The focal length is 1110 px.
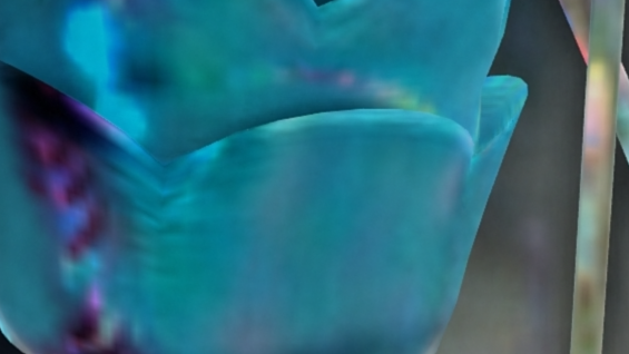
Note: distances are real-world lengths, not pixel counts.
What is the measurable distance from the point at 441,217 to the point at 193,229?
25mm

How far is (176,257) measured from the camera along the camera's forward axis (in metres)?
0.102

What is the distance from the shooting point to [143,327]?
105 millimetres

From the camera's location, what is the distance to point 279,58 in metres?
0.098

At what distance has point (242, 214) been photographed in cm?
10.0

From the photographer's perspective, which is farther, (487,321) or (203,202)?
(487,321)

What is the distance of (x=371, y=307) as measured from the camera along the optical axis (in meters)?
0.108

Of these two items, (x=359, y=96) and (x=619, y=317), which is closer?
(x=359, y=96)

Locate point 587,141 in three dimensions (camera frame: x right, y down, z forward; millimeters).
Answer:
(35, -5, 142)

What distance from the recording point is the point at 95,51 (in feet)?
0.333

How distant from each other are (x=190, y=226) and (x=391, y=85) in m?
0.023

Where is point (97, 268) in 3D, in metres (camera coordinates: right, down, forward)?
(-0.020, 0.009, 0.104)

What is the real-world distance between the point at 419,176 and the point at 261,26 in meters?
0.020

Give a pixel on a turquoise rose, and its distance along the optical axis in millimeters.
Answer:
(143,184), 100 millimeters

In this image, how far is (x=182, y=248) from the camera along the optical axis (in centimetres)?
10.1

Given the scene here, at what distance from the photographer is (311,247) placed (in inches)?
4.01

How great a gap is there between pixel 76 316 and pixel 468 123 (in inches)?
1.72
